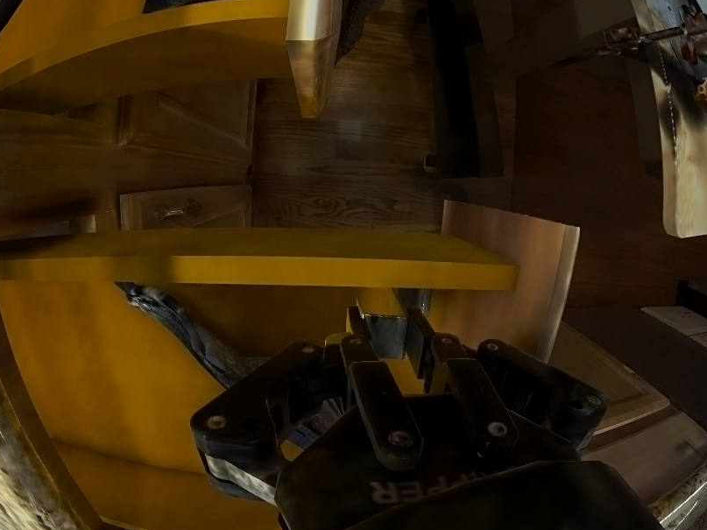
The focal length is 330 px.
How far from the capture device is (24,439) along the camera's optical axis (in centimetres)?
8.6

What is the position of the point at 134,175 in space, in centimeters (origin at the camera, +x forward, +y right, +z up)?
(27.2, -22.2, 9.6)

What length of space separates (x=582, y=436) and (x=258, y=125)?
98.1 cm

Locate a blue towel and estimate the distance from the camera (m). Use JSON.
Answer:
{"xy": [211, 347], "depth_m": 0.174}

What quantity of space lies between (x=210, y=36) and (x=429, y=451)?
0.623 feet

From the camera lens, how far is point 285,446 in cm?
26.9

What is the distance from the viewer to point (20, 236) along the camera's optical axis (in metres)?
0.538

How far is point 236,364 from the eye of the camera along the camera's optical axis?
0.592 ft

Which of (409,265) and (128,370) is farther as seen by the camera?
(128,370)

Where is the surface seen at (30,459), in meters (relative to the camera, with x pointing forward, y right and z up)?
(0.085, -0.168, -0.096)

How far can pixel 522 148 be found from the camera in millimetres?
958

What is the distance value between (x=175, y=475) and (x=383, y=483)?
33.2cm

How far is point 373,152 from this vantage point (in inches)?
36.32

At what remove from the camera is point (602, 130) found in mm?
962

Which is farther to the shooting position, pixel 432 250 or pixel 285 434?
pixel 432 250

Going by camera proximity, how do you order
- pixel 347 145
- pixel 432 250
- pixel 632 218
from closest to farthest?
pixel 432 250 → pixel 347 145 → pixel 632 218

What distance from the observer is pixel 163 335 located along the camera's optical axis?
230 millimetres

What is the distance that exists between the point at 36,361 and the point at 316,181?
32.26 inches
